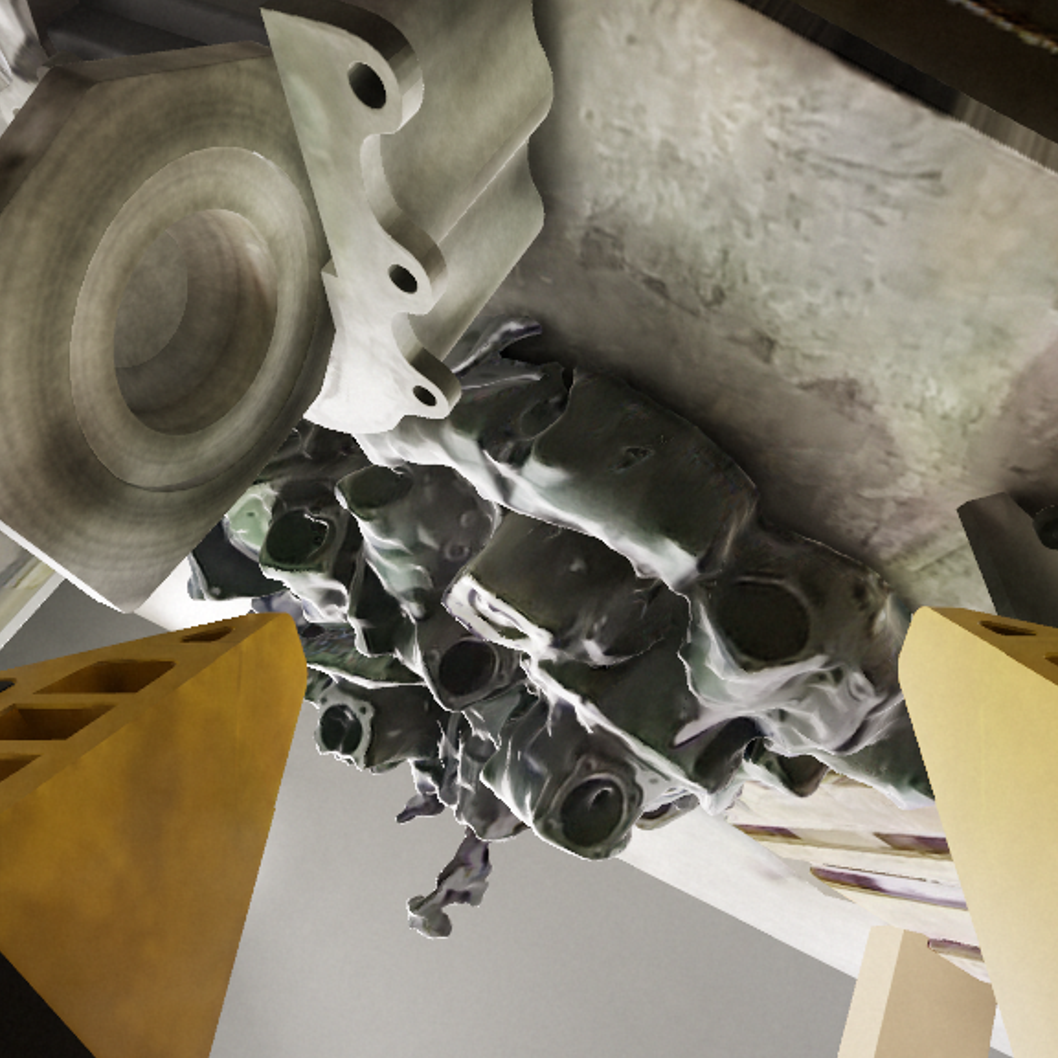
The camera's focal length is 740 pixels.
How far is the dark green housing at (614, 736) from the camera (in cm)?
52.3
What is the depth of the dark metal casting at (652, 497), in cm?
46.2
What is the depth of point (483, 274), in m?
0.363
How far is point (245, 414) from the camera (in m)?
0.300
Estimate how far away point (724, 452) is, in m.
0.504
